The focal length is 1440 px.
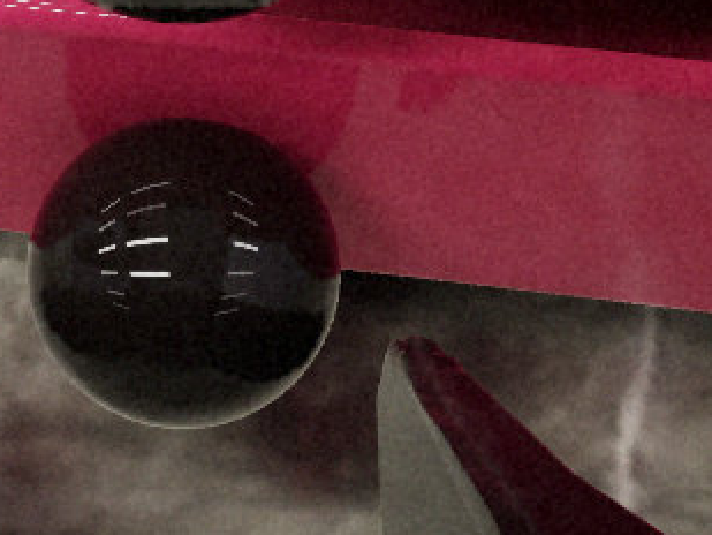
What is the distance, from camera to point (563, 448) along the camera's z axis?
0.579ft

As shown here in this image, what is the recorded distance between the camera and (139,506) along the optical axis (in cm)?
16.9

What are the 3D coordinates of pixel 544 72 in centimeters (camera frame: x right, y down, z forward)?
(1.6, -1.7, 12.7)

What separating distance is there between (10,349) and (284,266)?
57mm

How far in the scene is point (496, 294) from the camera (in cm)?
18.3

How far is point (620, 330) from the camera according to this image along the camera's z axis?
0.183 metres

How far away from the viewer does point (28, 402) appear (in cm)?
17.2

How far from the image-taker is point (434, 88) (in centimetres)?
13.0

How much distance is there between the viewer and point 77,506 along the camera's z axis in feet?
0.551

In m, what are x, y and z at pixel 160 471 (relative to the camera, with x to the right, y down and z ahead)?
(-0.023, 0.024, 0.171)

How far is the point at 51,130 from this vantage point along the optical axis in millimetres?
143

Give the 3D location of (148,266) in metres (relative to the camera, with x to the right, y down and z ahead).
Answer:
(-0.019, 0.000, 0.127)

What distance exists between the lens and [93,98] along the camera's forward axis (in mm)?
136
